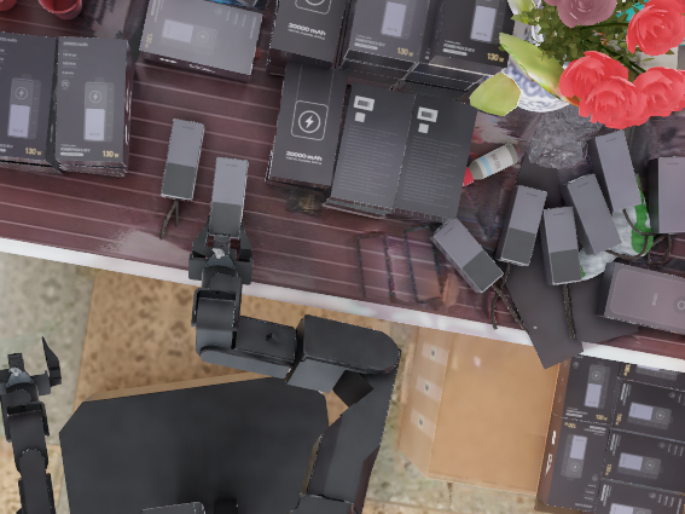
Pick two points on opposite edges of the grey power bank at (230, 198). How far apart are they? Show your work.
Actual size ≈ 5.3 cm
Edges: (211, 196), (243, 200)
Size in pixels = √((243 − 211)² + (200 − 196)²) = 32 px
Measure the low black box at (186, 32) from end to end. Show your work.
Actual size ≈ 18.3 cm
Edges: (145, 23), (255, 47)
Size in pixels = √((255 − 145)² + (47 − 23)²) = 113 px
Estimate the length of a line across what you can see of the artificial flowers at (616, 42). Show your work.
Actual size ≈ 23.1 cm
Edges: (500, 42), (681, 42)
Size in pixels = 681 − 500 = 181 px
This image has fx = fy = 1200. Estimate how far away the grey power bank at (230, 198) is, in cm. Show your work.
Depth = focal length × actual size ÷ size in pixels = 1200 × 5.3 ÷ 32 = 198.8 cm
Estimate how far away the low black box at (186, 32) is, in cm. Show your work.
Depth = focal length × actual size ÷ size in pixels = 1200 × 18.3 ÷ 113 = 194.3 cm
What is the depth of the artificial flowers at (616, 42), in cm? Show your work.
Depth = focal length × actual size ÷ size in pixels = 1200 × 23.1 ÷ 181 = 153.1 cm
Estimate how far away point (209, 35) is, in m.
1.95
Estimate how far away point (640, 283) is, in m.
2.04
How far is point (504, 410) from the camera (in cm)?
256.4
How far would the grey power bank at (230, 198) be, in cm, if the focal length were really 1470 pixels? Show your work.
Depth = focal length × actual size ÷ size in pixels = 1470 × 5.3 ÷ 32 = 243.5 cm
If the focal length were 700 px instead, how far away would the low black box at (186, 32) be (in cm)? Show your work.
Depth = focal length × actual size ÷ size in pixels = 700 × 18.3 ÷ 113 = 113.4 cm
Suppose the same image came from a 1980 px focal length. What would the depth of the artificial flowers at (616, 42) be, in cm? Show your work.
Depth = focal length × actual size ÷ size in pixels = 1980 × 23.1 ÷ 181 = 252.7 cm
